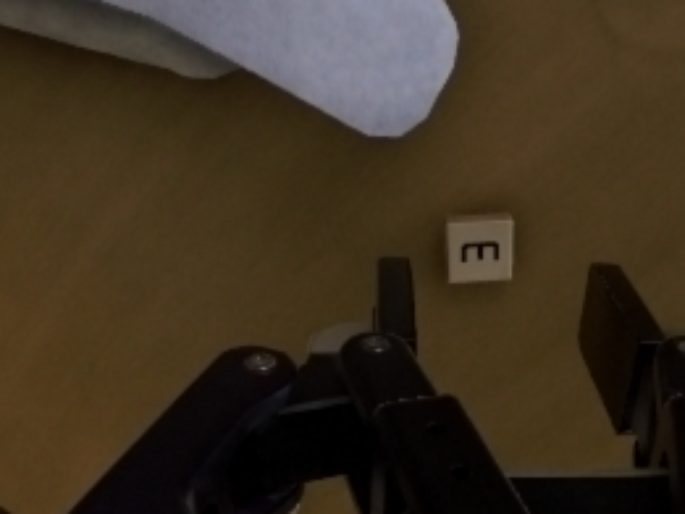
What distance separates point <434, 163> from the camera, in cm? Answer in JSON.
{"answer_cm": 21.7}
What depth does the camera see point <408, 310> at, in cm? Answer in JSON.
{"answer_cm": 14.3}
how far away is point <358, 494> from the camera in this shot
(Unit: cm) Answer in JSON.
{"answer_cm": 12.6}
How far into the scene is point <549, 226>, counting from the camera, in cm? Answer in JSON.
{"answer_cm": 22.4}
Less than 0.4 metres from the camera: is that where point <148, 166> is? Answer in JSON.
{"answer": true}
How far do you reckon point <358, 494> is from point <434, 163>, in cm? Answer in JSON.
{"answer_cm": 11.4}
